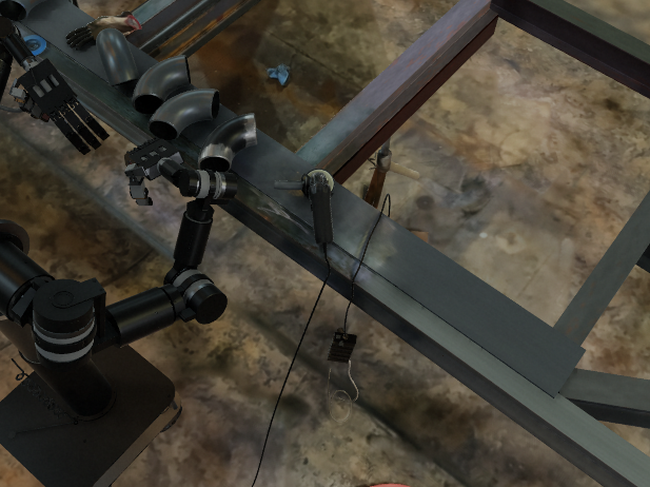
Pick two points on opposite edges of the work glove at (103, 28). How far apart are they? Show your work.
Real size: about 27.4 cm
Endpoints: (67, 40), (135, 18)
Size in pixels = sqrt((135 - 67)^2 + (40 - 18)^2) = 71 px
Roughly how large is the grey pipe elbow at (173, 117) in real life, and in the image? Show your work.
Real size: about 28.0 cm
Endpoints: (149, 130), (218, 95)
Size in pixels = sqrt((218 - 149)^2 + (130 - 95)^2) = 77 px
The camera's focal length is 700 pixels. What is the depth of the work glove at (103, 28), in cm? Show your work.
Depth = focal length * real size / size in pixels = 700 * 27.4 / 71 = 270.1 cm
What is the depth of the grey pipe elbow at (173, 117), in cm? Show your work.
Depth = focal length * real size / size in pixels = 700 * 28.0 / 77 = 254.5 cm
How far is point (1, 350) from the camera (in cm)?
336.3
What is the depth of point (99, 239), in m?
3.69
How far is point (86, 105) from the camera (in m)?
2.77
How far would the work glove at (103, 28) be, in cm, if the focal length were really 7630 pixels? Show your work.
Depth = focal length * real size / size in pixels = 7630 * 27.4 / 71 = 2944.5 cm
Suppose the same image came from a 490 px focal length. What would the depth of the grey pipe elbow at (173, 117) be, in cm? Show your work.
Depth = focal length * real size / size in pixels = 490 * 28.0 / 77 = 178.2 cm
